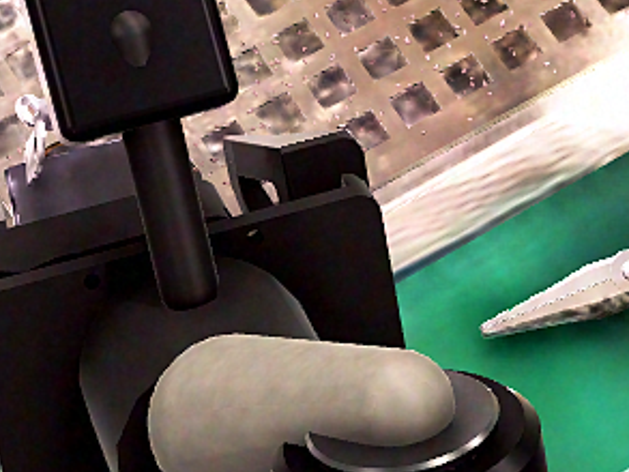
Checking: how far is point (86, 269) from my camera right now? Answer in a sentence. From the viewpoint of this photo, point (86, 269) is 80.1cm away.
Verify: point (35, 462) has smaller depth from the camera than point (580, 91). yes
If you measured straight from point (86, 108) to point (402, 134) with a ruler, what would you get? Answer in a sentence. The straight-line distance between point (86, 108) and point (402, 134) is 22.3cm.
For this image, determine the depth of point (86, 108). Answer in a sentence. Point (86, 108) sits 76.5cm from the camera.
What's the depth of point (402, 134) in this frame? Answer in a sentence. Point (402, 134) has a depth from the camera of 97.4cm.
